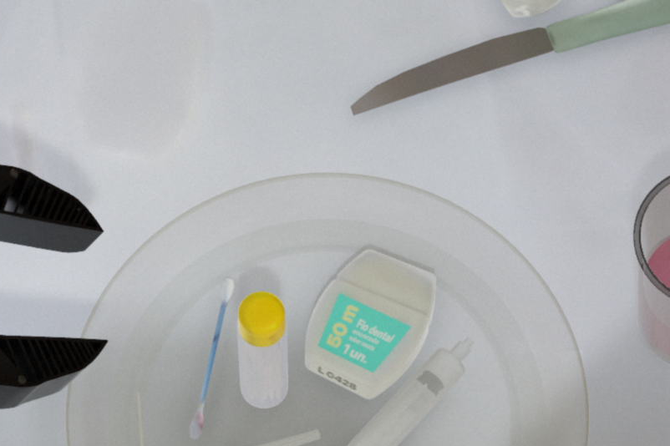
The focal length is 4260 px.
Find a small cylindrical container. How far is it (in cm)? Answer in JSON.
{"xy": [255, 384], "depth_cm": 192.4}
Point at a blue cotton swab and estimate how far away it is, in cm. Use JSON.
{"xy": [225, 297], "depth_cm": 196.8}
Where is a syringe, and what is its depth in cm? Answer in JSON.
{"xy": [369, 444], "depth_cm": 192.7}
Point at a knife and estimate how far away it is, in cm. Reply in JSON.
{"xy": [597, 31], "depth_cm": 201.3}
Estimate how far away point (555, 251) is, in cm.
198.3
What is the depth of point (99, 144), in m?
2.013
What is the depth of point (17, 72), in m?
2.029
